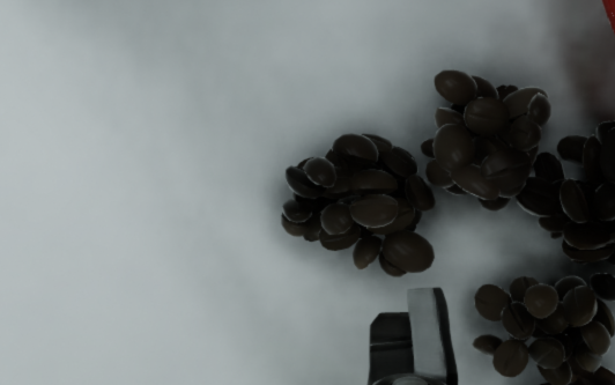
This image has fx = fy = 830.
The depth of pixel (93, 308) is 8.5 inches.
Between pixel (93, 308) and pixel (65, 2), the distance is 3.0 inches.
Pixel (386, 349) appears at a camera distance of 5.6 inches.
The camera is separated from pixel (182, 149) by 7.8 inches.
Along the camera's viewing axis, pixel (338, 289) is 8.2 inches out.
The depth of pixel (74, 343) is 8.7 inches.
The segment joining pixel (182, 149) and pixel (386, 349) has a length of 3.2 inches.
